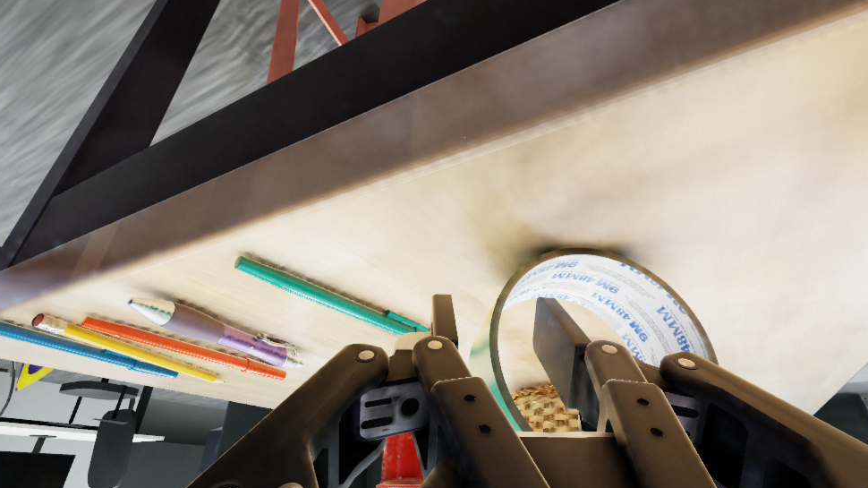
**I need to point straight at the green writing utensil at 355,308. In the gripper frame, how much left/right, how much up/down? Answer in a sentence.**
It's 2.4 inches to the left and 0.8 inches down in the gripper's frame.

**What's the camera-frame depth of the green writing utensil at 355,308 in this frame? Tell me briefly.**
It's 8.8 inches away.

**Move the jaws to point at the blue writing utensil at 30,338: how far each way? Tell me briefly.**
Approximately 10.7 inches to the left and 2.4 inches down.

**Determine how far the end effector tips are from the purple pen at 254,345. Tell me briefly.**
Around 7.0 inches to the purple pen at 254,345.

